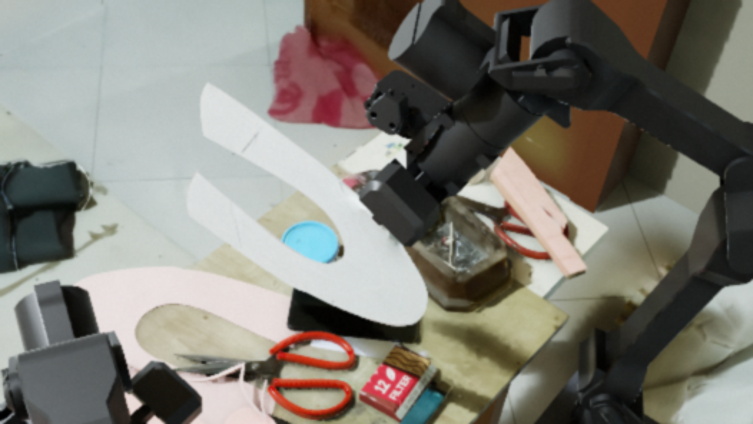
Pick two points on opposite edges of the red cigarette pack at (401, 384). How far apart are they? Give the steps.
Physical size ≈ 6.1 cm
Opposite edges: (377, 368), (419, 397)
Size in pixels = √((419 - 377)² + (397 - 368)²) = 51 px
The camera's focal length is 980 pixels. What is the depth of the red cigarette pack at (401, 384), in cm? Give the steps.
Depth = focal length · physical size / size in pixels = 980 · 6.1 / 51 = 117.2 cm
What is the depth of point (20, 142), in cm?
218.0
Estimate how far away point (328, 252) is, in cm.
124.1
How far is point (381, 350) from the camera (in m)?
1.206
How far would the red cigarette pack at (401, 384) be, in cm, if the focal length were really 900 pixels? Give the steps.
Depth = focal length · physical size / size in pixels = 900 · 6.1 / 51 = 107.6 cm
